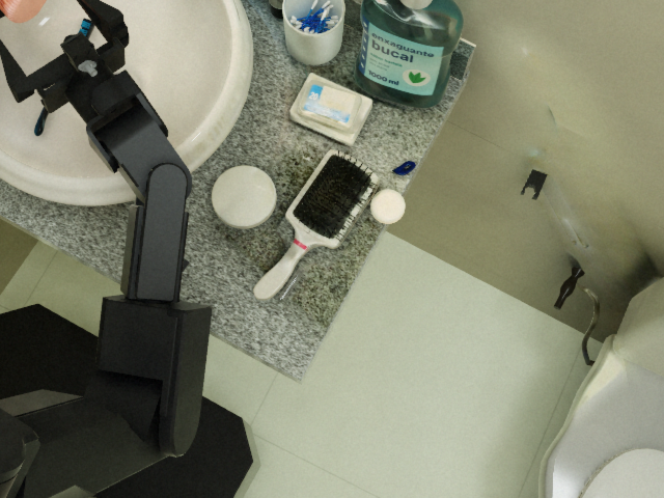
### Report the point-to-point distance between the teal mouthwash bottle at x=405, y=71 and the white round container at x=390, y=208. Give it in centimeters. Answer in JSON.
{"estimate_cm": 17.9}

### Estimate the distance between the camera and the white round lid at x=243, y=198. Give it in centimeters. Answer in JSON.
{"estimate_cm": 115.7}

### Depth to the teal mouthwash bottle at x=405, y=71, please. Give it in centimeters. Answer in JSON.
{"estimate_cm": 112.4}

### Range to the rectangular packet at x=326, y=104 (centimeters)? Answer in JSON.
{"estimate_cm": 116.8}

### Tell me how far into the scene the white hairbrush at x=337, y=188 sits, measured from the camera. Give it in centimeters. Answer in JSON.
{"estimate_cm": 115.6}

